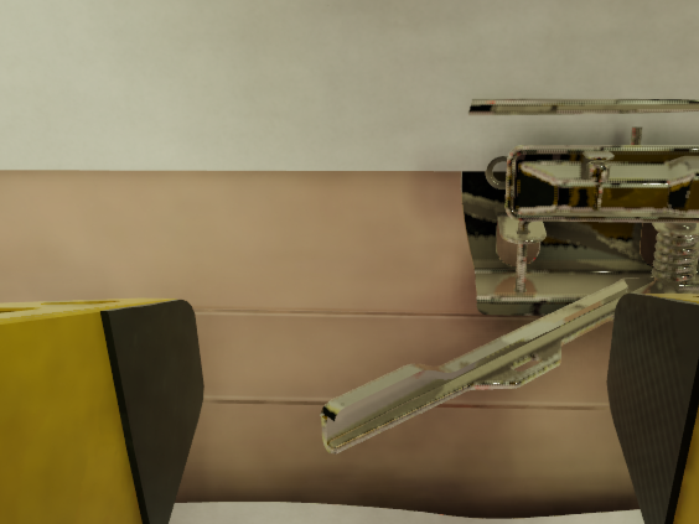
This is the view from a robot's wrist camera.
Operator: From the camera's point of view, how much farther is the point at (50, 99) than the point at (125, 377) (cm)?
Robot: 5.2 centimetres.
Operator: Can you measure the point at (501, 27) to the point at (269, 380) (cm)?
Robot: 7.3 centimetres.
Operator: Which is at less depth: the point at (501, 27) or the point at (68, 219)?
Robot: The point at (501, 27).
